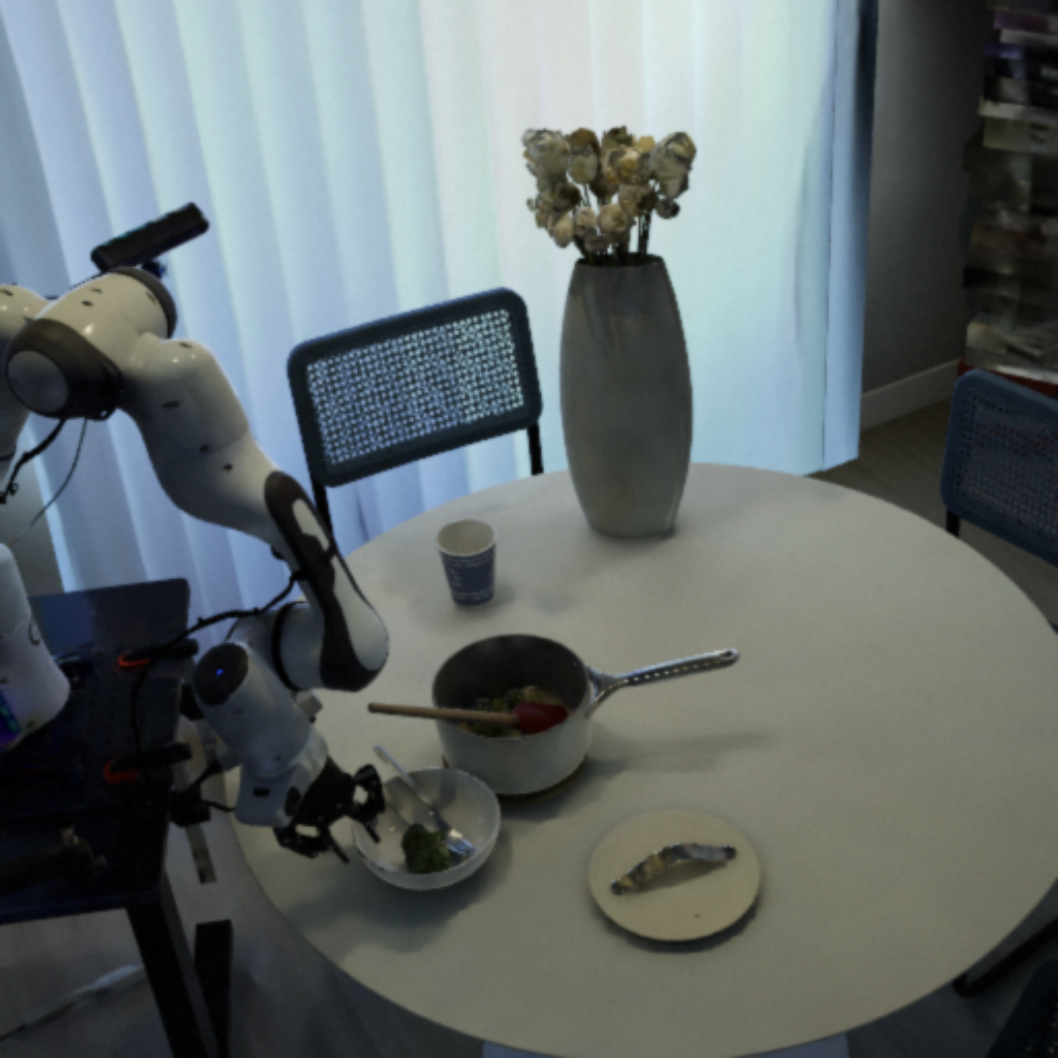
Question: Which one's nearer, the chair @ (532, 397) or the saucepan @ (496, 666)? Tell me briefly.
Answer: The saucepan is the nearer one.

Question: How wide does the vase measure? Tell me briefly.
Answer: Maybe 0.19 m.

Question: Find the depth of the fork. Tell me briefly.
Answer: It's roughly 2.05 m from the lens.

Question: How far into the scene is the flowers, counting from the camera? Tell me briefly.
Answer: Somewhere near 2.27 m.

